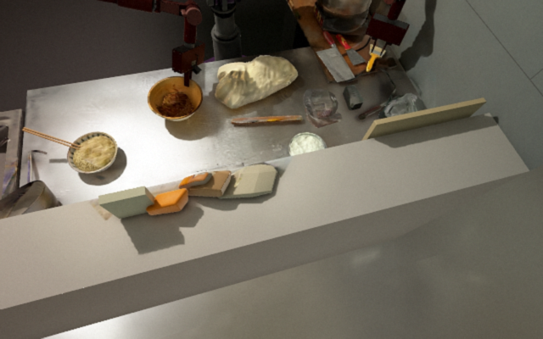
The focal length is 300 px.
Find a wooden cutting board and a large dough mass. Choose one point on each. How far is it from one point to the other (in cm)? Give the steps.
Wooden cutting board: pixel (311, 25), depth ≈ 157.2 cm
Large dough mass: pixel (266, 72), depth ≈ 129.9 cm
Gap across the image ≈ 40.7 cm
Depth gap = 157.2 − 129.9 = 27.3 cm
Distance = √(gap across the image² + depth gap²) = √(40.7² + 27.3²) = 49.0 cm
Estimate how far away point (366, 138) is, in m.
1.026
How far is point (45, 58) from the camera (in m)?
2.407
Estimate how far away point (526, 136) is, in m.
0.979
